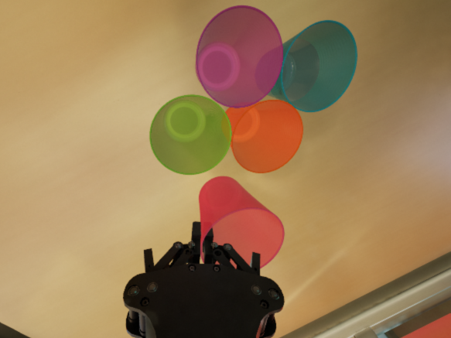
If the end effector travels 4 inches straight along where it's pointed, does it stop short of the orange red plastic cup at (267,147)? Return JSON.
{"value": false}

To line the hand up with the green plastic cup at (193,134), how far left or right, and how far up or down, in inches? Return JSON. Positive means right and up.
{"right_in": -0.4, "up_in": 2.5}

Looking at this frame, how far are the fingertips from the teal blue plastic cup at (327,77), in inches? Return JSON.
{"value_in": 7.9}

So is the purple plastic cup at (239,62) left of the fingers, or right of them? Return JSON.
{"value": "right"}

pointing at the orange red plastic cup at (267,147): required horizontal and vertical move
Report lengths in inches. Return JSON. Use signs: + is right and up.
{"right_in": 3.2, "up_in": 2.1}

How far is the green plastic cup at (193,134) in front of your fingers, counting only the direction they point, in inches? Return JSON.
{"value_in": 4.2}

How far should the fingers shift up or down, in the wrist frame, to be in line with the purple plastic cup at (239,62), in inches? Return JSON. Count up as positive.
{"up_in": 5.9}

